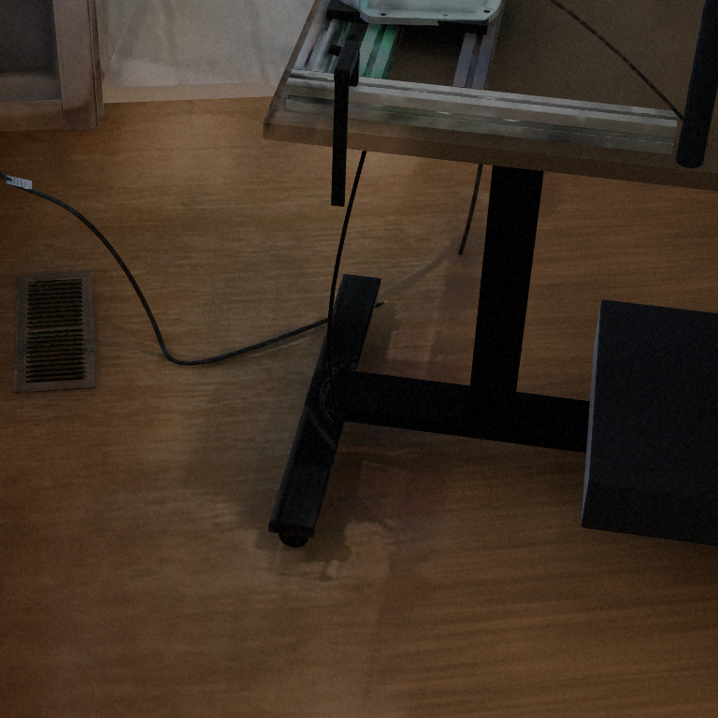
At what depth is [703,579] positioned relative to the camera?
89.18 inches

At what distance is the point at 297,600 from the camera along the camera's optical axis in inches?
86.76

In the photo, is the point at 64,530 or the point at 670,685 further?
the point at 64,530

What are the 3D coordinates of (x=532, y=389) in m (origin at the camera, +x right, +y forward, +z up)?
(0.287, 2.596, -0.050)

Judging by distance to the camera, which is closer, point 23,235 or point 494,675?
point 494,675

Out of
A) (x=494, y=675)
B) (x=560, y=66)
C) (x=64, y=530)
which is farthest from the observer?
(x=64, y=530)

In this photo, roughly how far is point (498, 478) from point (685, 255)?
74.3 centimetres

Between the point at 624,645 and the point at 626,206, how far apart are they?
1.143 meters

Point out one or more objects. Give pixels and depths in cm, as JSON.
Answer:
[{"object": "power cord", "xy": [13, 182], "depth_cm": 244.2}, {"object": "cable", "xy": [330, 313], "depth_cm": 216.8}]

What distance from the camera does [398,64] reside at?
1.973 meters

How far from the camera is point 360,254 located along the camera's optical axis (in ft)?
9.479

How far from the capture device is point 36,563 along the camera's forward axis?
224.3cm

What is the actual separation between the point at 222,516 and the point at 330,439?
0.197 m

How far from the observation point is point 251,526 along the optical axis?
7.601 feet

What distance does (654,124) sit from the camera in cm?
179.8

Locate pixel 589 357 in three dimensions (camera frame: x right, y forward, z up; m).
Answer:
(0.392, 2.669, 0.002)

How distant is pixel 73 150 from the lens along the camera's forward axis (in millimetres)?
3147

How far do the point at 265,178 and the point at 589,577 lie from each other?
118.4 centimetres
